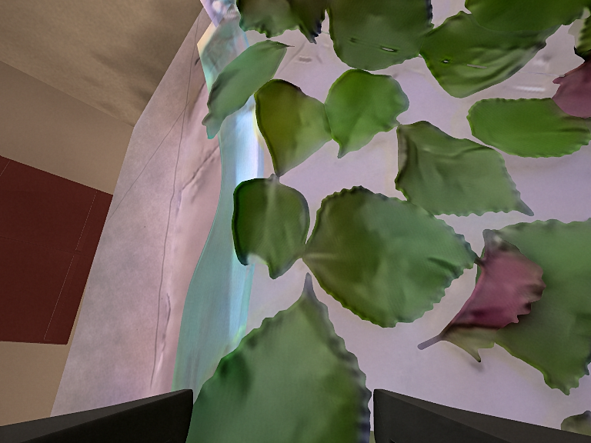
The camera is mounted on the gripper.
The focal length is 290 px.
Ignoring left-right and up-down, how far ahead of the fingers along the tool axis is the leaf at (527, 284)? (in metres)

0.038m

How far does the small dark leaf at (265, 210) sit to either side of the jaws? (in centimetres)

Left by 1.3cm

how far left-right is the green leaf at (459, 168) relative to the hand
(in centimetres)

Right by 10.0cm

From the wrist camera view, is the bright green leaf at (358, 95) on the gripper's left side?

No

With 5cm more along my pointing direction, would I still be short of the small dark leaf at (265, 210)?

Yes

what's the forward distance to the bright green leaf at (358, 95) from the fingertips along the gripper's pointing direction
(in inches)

4.8in

